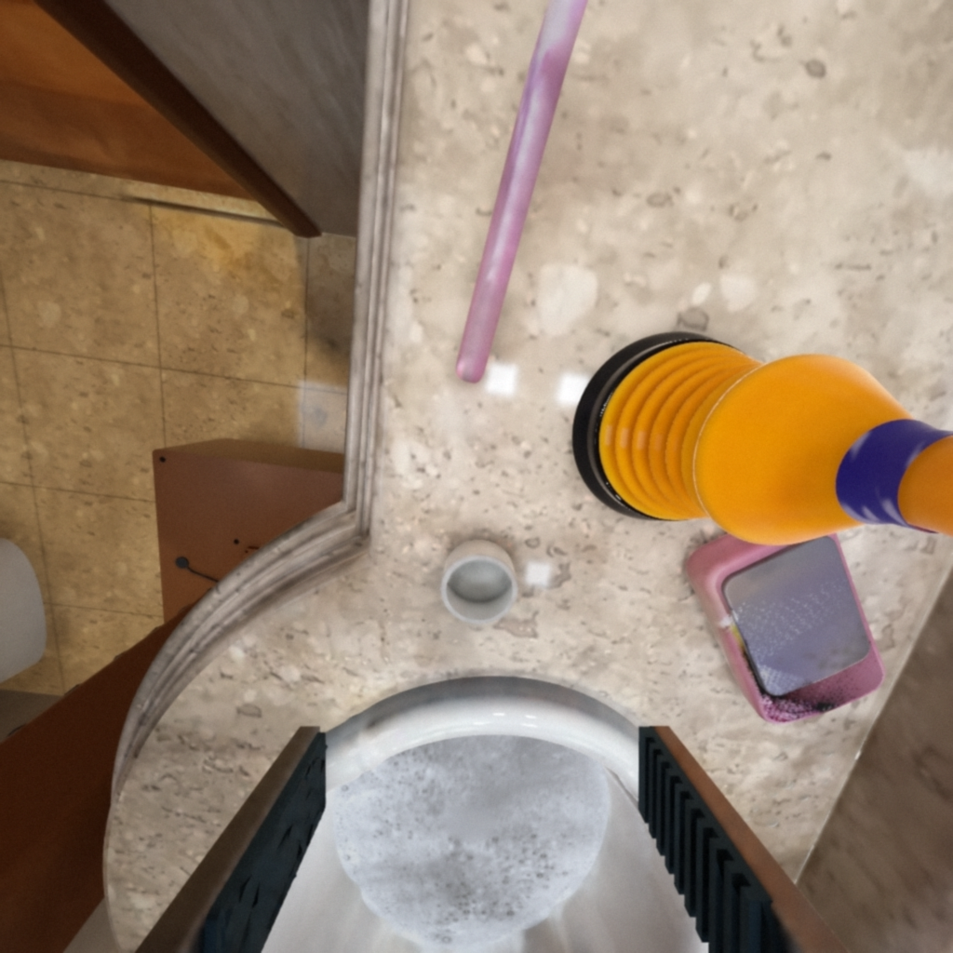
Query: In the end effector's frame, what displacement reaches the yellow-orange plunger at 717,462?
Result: 7.1 cm to the right, 8.7 cm up and 0.8 cm forward
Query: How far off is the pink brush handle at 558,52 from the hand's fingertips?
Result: 23.2 cm
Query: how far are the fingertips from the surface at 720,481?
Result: 10.9 cm
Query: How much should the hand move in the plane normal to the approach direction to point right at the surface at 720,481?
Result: 7.3 cm to the right and 8.1 cm up
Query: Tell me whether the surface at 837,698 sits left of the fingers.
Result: No
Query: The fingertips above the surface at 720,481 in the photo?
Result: No
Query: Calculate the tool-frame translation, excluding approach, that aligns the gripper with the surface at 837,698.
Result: 20.1 cm to the right and 4.3 cm down
